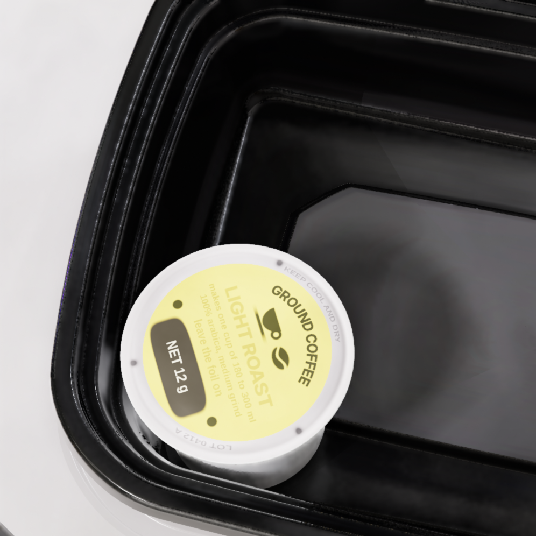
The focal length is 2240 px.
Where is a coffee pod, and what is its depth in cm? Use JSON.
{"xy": [191, 364], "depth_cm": 48.2}
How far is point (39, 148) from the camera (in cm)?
56.2
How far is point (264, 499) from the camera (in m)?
0.482
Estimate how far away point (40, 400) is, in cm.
53.5
